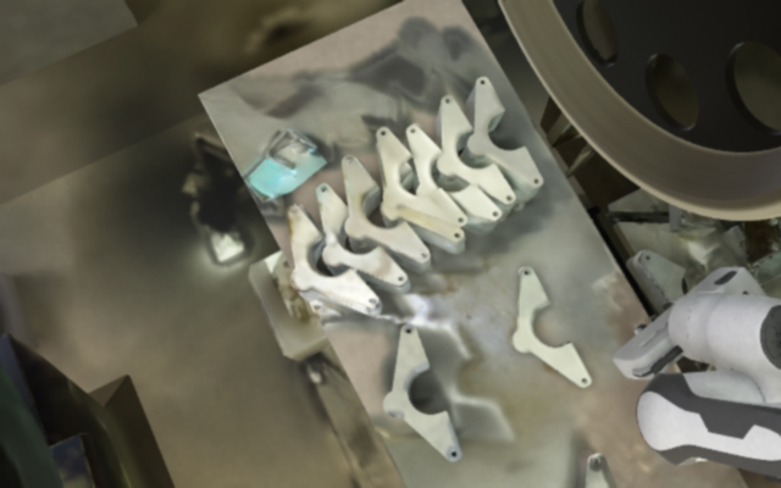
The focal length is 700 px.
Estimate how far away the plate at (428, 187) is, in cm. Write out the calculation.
Actual span ≈ 10.2 cm
Edges: (422, 131), (432, 193)
Span in pixels = √((432 - 422)² + (193 - 131)²) = 63 px
Depth = focal length × actual span / span in pixels = 700 × 10.2 / 63 = 113.3 cm
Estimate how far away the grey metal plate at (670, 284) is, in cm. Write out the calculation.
Actual span ≈ 7.2 cm
Edges: (654, 252), (683, 291)
Span in pixels = √((683 - 654)² + (291 - 252)²) = 49 px
Depth = focal length × actual span / span in pixels = 700 × 7.2 / 49 = 102.9 cm
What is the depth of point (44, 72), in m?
2.07
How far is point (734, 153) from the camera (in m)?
0.71
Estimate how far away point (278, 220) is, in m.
1.11
